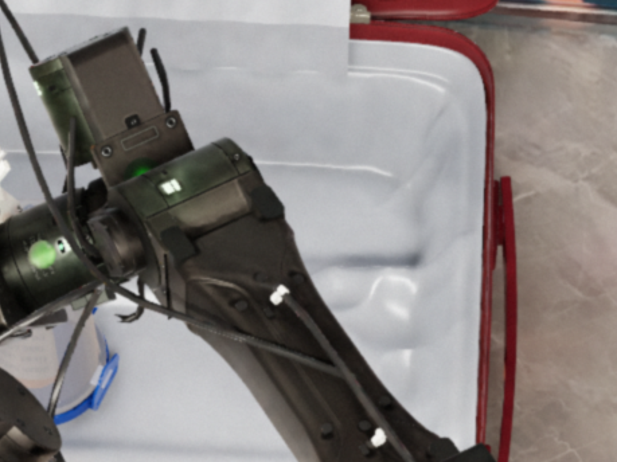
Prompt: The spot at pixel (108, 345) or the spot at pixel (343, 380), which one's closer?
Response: spot at pixel (343, 380)

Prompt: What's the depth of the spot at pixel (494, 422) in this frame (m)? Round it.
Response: 2.3

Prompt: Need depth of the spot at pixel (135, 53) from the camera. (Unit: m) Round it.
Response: 2.0

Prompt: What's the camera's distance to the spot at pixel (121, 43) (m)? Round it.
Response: 2.0

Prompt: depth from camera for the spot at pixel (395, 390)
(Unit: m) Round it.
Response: 2.3

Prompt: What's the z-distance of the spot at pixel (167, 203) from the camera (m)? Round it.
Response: 2.0

